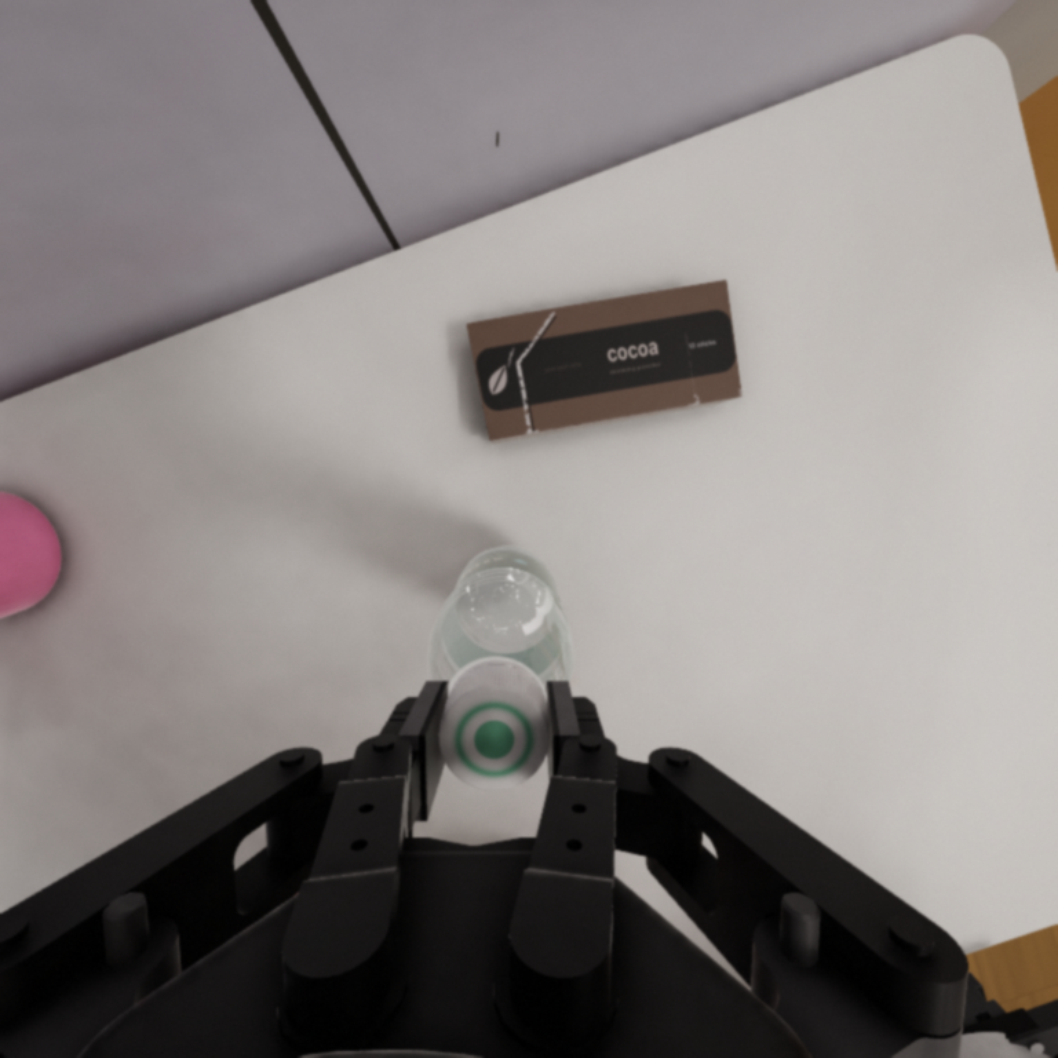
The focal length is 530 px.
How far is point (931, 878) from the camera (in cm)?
38.5
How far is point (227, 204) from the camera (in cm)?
24.6
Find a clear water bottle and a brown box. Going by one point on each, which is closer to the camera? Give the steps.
Clear water bottle: pixel (485, 599), depth ≈ 19.1 cm
Brown box: pixel (641, 378), depth ≈ 30.7 cm
Comparison: 19.1 < 30.7
Closer: clear water bottle
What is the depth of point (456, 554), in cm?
35.2
